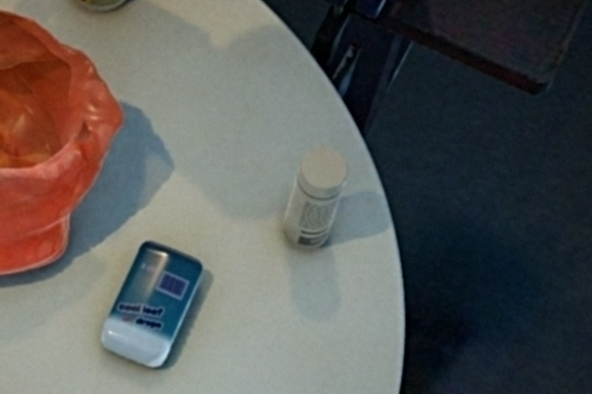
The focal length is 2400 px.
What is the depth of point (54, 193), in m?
2.006
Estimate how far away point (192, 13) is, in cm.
224.0
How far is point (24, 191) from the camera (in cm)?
199.3
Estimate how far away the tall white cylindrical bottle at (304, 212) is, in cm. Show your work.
Physical size: about 4.1 cm
Edge pixels: (287, 207), (332, 221)
Apparent size = sqrt((332 - 287)^2 + (221 - 207)^2) = 47 px
Distance from the camera = focal length * physical size / apparent size = 2400 * 4.1 / 47 = 209.4 cm
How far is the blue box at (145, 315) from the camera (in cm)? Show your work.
Physical size: about 10.5 cm
Edge pixels: (127, 358), (175, 249)
Apparent size = sqrt((175 - 127)^2 + (358 - 249)^2) = 119 px
Distance from the camera = focal length * physical size / apparent size = 2400 * 10.5 / 119 = 211.8 cm
